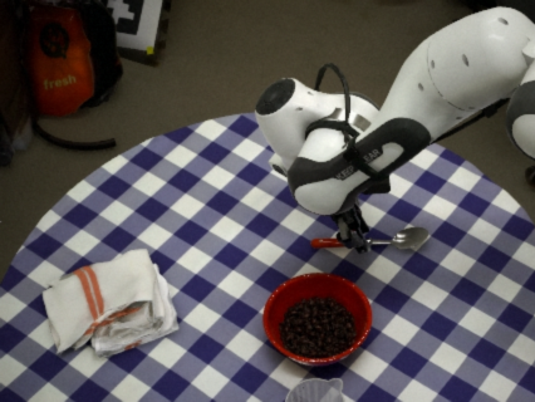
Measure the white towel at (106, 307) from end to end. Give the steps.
Actual span ≈ 19.4 cm
Endpoints: (49, 327), (168, 286)
Apparent span = √((168 - 49)² + (327 - 286)²) = 126 px
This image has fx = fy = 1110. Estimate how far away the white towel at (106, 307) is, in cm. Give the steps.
Depth = focal length · actual span / apparent span = 1110 · 19.4 / 126 = 170.9 cm
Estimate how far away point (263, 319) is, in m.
1.665
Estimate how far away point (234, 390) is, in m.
1.651
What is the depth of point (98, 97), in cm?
309.1
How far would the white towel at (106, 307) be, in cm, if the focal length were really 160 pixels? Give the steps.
Depth = focal length · actual span / apparent span = 160 · 19.4 / 126 = 24.6 cm
